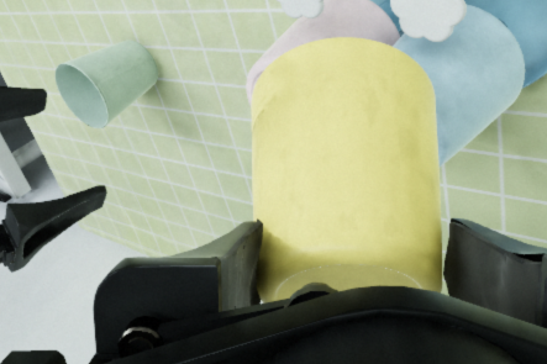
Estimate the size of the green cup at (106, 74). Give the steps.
Actual size ≈ 10.2 cm
Edges: (68, 107), (142, 45)
Size in the image = √((142 − 68)² + (107 − 45)²) = 97 px
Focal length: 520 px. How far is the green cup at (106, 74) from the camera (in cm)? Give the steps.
Depth = focal length × actual size / size in the image = 520 × 10.2 / 97 = 54.7 cm
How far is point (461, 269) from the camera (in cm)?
15.6
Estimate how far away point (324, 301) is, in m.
0.084
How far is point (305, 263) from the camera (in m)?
0.144
